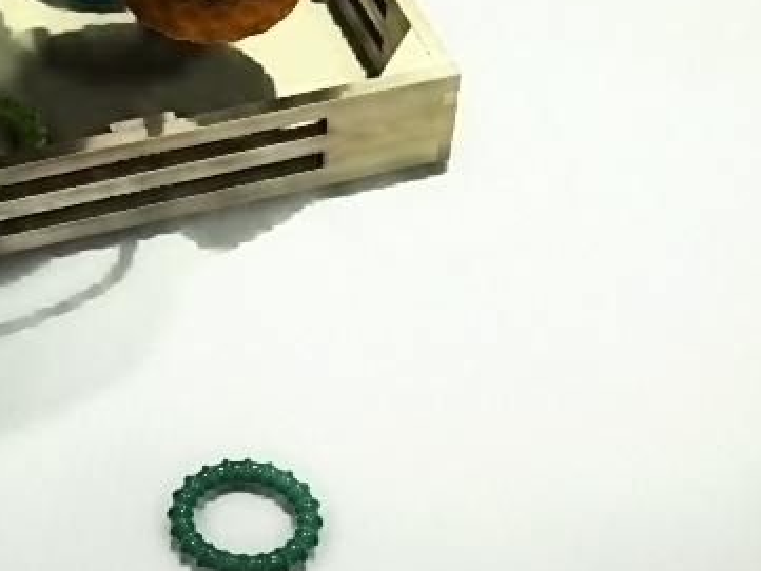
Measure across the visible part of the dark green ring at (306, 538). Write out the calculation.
True size: about 6.0 cm
Opposite edges: (173, 525), (318, 512)
Size in pixels = sqrt((318 - 173)^2 + (525 - 512)^2) = 146 px
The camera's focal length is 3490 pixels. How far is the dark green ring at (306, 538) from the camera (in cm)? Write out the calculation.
Depth = focal length * true size / size in pixels = 3490 * 6.0 / 146 = 143.4 cm
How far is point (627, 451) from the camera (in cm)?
148.3
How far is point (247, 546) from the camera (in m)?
1.439
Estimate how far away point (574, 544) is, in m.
1.444
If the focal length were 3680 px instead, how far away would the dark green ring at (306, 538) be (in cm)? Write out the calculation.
Depth = focal length * true size / size in pixels = 3680 * 6.0 / 146 = 151.2 cm
